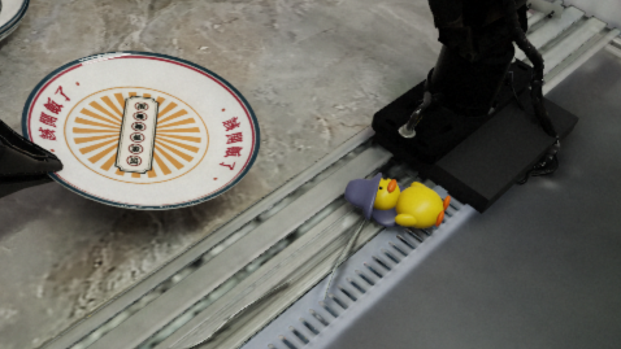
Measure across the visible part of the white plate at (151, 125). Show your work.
True size ≈ 17.8 cm
Edge pixels: (22, 130), (259, 130)
Size in the image = 259 - 22 = 237 px
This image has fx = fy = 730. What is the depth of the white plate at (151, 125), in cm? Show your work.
Distance from the camera = focal length * true size / size in the image = 730 * 17.8 / 237 = 54.8 cm
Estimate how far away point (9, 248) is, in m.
0.537
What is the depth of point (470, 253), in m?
0.595
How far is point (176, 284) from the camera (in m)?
0.537
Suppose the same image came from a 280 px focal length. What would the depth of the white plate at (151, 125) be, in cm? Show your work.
Distance from the camera = focal length * true size / size in the image = 280 * 17.8 / 237 = 21.0 cm
